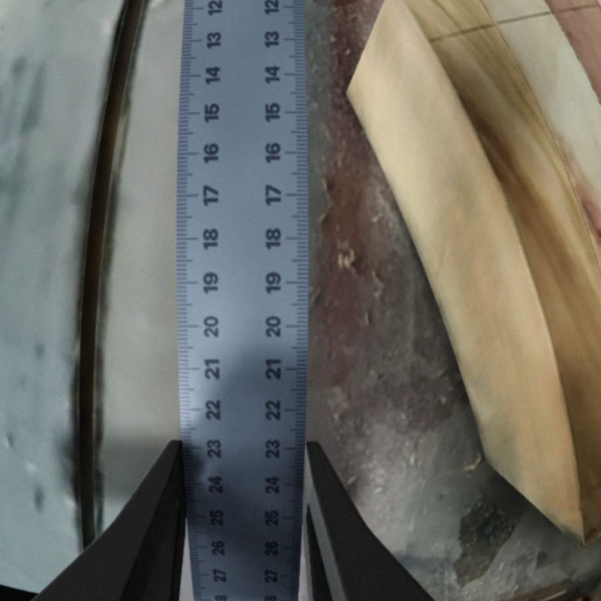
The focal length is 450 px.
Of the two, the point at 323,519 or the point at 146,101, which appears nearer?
the point at 323,519

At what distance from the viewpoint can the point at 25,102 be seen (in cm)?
16.7

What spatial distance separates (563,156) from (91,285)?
18.5 centimetres

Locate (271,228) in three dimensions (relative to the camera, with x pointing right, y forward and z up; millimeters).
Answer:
(-6, 100, 16)

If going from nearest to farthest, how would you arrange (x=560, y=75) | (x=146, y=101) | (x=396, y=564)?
(x=396, y=564) → (x=560, y=75) → (x=146, y=101)

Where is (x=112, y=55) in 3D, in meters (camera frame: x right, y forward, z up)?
(-0.082, 0.169, 0.112)

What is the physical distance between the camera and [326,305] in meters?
0.182

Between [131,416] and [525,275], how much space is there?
0.160m

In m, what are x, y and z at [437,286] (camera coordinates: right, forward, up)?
(0.055, 0.176, 0.006)

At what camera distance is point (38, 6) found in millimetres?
164

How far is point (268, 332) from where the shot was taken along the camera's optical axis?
10.2 centimetres

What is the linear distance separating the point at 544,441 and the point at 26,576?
10.15 inches

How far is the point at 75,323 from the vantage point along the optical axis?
0.175 m

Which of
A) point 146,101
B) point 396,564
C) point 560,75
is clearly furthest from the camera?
point 146,101

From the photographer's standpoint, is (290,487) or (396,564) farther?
(290,487)

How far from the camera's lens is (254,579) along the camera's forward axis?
10.7cm

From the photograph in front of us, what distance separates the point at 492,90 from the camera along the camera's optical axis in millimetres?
101

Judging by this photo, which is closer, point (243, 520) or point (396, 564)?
point (396, 564)

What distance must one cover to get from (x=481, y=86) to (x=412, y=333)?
108 mm

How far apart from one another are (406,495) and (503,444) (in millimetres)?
53

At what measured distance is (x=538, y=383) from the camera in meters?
0.118

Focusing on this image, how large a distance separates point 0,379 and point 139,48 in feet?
0.547

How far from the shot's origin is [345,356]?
18.4 cm
